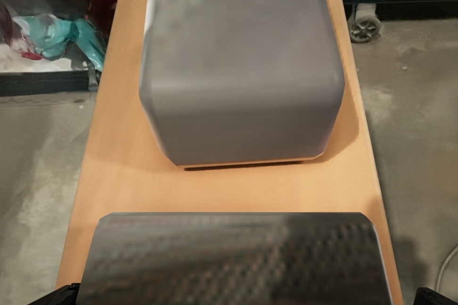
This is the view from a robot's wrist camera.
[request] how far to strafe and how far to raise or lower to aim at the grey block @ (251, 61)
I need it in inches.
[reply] 0.0 in right / 2.3 in up
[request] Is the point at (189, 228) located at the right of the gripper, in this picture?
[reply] no
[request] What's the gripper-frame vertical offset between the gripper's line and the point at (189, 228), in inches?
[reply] 0.8 in up
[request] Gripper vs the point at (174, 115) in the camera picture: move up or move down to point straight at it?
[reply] up
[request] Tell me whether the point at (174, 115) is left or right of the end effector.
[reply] left
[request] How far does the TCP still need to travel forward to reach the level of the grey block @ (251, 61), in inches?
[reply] 1.8 in
